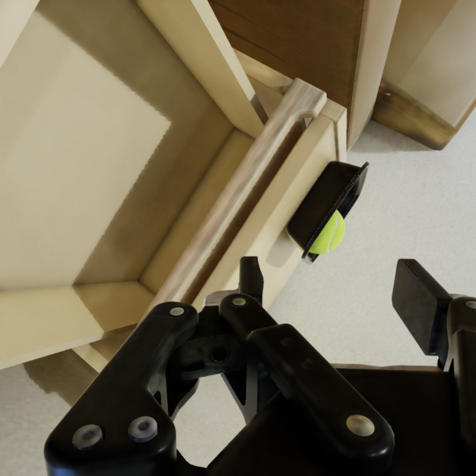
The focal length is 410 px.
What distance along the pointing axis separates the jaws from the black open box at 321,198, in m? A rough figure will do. 0.33 meters.
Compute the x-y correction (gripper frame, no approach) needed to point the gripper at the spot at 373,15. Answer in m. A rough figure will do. Right: 0.10 meters; up: 0.15 meters.
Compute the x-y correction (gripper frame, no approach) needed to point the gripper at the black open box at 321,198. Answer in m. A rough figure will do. Right: 0.06 meters; down: 0.06 meters.
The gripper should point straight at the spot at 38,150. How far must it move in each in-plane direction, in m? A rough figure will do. Left: 0.22 meters; up: 0.02 meters.
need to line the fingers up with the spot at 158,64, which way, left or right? Left.
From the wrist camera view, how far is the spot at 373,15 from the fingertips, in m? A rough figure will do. 0.40 meters.
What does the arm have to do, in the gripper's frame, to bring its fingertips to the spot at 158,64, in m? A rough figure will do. Left: 0.13 meters; up: 0.10 meters; forward: 0.30 meters.
